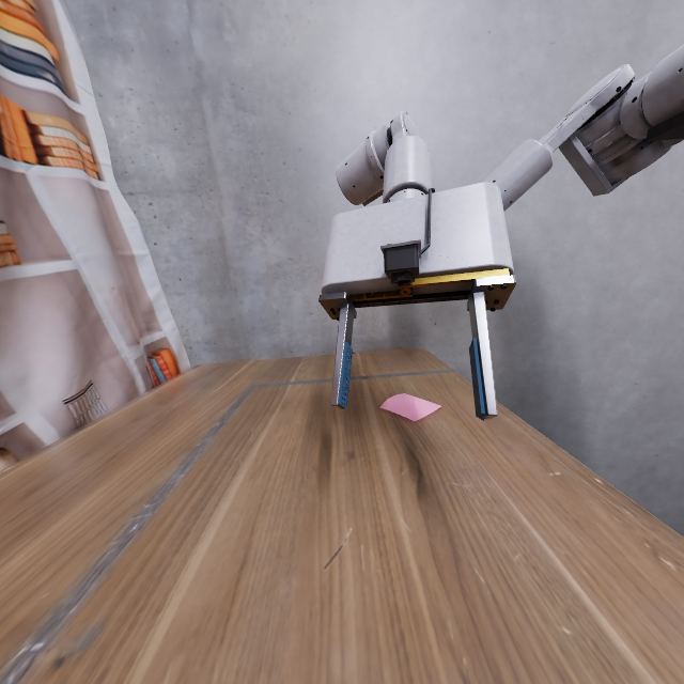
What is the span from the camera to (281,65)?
63.1 cm

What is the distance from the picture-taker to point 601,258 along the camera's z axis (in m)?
0.718

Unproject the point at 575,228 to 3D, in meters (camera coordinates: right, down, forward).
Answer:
(0.688, -0.335, 0.702)

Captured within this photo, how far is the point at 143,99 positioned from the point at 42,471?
909 millimetres

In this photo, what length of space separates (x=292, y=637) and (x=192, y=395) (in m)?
0.494

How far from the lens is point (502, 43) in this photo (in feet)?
2.022

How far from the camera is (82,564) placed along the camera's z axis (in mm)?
202

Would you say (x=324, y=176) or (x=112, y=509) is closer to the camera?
(x=112, y=509)

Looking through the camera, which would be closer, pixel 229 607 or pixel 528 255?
pixel 229 607

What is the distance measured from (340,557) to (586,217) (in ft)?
3.367

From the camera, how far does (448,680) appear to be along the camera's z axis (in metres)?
0.130

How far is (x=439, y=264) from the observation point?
0.615 ft

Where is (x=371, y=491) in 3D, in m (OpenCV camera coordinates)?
(0.031, 0.158, 0.253)

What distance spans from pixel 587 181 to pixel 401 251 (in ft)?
1.864

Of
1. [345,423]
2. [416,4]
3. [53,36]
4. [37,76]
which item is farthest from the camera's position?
[416,4]

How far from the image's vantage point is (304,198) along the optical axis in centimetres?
69.4

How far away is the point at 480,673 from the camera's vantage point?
131 mm
